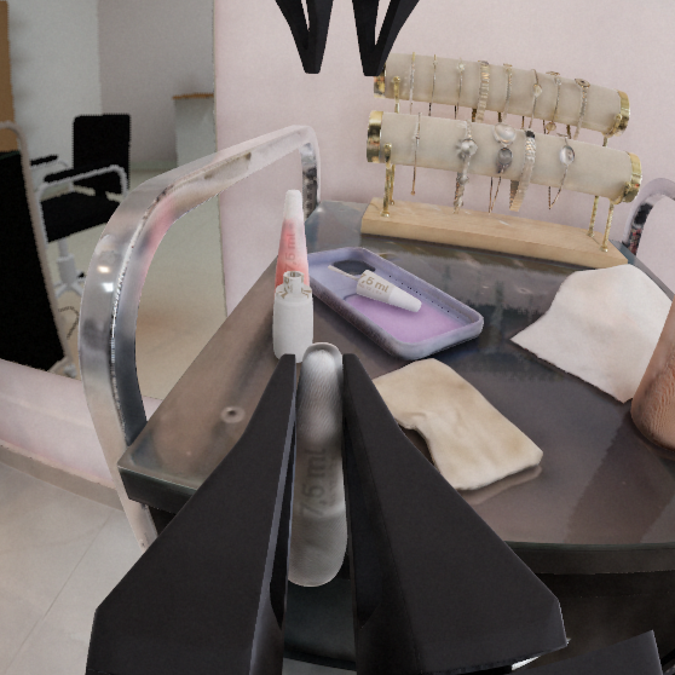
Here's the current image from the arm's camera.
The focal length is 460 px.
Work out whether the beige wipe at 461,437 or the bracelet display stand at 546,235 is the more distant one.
the bracelet display stand

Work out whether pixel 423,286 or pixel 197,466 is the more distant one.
pixel 423,286

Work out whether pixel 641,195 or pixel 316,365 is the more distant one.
pixel 641,195

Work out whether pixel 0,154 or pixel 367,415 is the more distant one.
pixel 0,154

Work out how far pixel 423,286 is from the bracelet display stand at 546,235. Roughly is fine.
About 9 inches, straight-line.

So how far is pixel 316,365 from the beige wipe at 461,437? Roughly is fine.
roughly 5 inches

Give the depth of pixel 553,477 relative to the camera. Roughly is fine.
Depth: 8 inches.

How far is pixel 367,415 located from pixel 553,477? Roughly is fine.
Approximately 6 inches.

